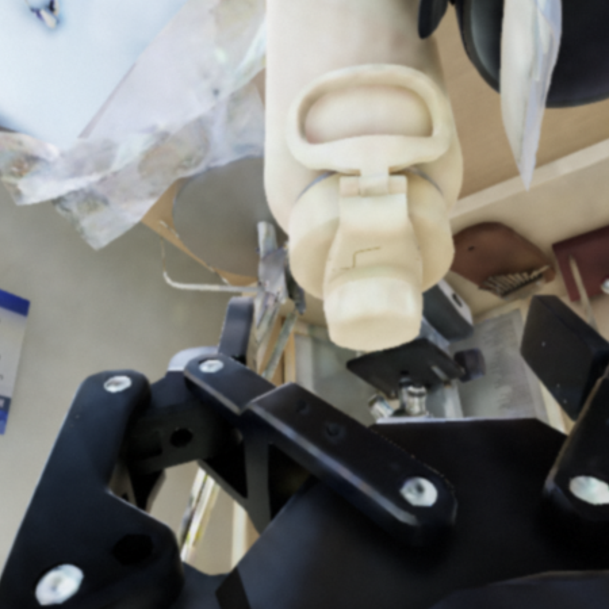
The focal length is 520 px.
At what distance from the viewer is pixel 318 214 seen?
0.655 ft

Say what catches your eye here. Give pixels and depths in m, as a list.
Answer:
- brown wooden thumb piano [485, 264]: 0.566 m

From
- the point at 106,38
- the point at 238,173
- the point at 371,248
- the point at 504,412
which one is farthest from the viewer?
the point at 504,412

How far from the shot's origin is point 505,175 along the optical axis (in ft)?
1.64

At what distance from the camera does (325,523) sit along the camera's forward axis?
0.252ft

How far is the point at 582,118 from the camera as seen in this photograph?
445 mm

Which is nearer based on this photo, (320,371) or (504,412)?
(504,412)

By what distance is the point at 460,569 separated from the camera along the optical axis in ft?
0.23

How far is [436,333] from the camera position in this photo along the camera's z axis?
2.038ft

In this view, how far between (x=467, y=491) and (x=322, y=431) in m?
0.03

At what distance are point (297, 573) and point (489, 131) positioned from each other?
45.8 centimetres

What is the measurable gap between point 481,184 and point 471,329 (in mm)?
197

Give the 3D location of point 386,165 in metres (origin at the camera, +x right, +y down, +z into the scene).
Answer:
(0.029, -0.049, 0.186)

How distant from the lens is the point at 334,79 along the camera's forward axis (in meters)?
0.20

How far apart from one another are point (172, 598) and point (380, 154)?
0.511ft

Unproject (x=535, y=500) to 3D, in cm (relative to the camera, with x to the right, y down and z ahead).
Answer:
(3.7, 3.1, 8.0)

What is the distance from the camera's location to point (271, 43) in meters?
0.27

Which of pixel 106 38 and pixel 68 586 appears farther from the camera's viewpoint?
pixel 106 38
